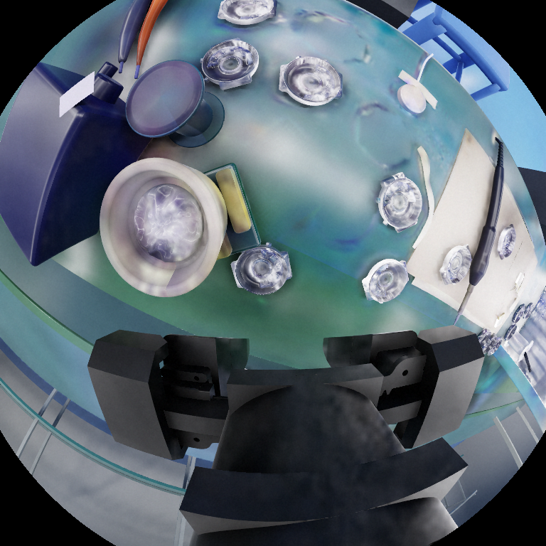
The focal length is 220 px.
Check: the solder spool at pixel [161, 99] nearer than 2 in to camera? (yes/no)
no

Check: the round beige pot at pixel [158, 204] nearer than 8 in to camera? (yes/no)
yes

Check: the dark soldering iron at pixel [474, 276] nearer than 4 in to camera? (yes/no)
no

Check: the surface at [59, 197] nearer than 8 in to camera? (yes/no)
yes

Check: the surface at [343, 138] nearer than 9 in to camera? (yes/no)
yes

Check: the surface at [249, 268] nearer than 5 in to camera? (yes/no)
no

